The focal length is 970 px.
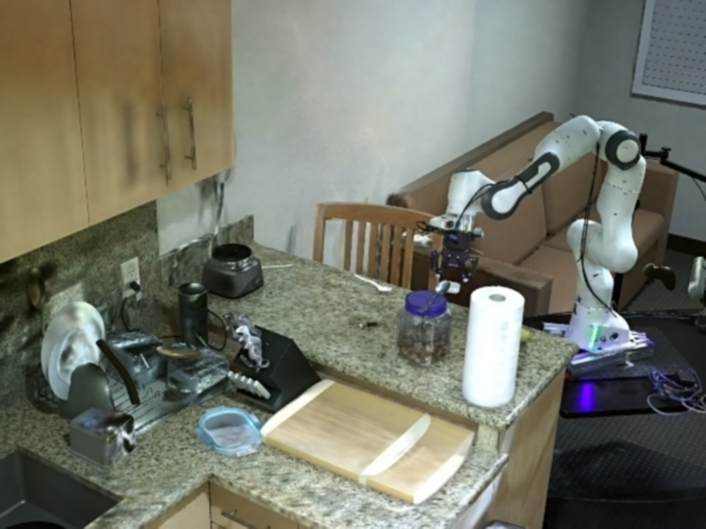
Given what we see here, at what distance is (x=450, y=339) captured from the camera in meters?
2.77

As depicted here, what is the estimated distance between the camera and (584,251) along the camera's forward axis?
292.8cm

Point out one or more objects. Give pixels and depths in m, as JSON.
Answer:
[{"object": "paper towel roll", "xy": [496, 378], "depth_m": 2.427}, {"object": "clear jar", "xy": [432, 332], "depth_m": 2.581}, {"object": "wooden chair", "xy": [355, 212], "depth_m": 3.514}, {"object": "wooden cutting board", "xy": [415, 467], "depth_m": 2.365}]

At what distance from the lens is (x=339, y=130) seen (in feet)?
12.03

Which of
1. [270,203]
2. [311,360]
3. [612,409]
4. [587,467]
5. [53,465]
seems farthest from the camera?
[587,467]

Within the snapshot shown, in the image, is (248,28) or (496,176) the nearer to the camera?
(248,28)

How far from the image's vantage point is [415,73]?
405.6 cm

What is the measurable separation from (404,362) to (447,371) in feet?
0.40

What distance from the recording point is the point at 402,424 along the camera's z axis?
2529mm

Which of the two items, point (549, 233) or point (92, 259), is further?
point (549, 233)

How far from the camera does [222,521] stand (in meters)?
2.48

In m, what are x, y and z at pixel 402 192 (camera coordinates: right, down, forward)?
(0.209, -0.308, 4.138)

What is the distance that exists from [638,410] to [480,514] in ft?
2.26

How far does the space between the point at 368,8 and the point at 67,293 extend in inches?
64.73

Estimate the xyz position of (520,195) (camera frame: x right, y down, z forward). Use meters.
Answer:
(0.472, -0.195, 2.741)

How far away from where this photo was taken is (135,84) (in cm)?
225.7

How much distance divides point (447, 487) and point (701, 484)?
6.060ft

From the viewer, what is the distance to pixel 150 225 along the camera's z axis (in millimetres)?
2881
